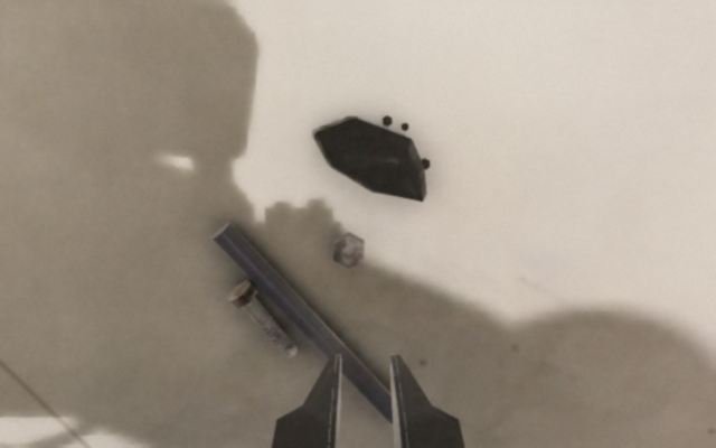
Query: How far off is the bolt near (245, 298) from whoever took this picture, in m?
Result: Roughly 0.207 meters.
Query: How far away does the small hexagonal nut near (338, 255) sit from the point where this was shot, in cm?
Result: Looks like 20.7 centimeters.
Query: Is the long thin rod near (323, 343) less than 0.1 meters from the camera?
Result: no
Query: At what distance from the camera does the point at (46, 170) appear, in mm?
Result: Roughly 200 millimeters from the viewpoint.
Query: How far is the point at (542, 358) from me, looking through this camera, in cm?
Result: The depth is 22.9 centimeters.
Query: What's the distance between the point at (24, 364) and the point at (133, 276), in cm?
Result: My estimate is 6.3 centimeters.
